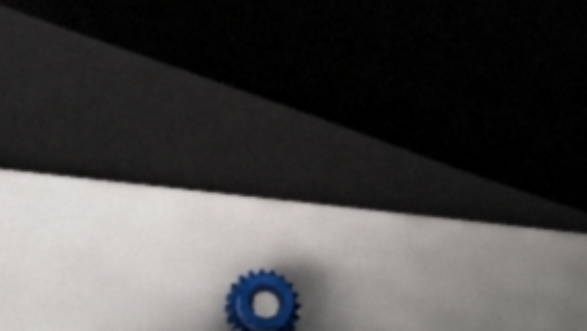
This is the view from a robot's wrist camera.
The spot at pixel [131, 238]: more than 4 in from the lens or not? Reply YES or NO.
YES
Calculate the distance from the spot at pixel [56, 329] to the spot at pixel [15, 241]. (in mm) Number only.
33
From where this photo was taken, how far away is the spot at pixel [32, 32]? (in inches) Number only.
7.9
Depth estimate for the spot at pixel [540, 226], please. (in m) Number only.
0.197
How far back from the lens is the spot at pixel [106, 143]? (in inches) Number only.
7.3
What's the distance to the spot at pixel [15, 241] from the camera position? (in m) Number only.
0.160
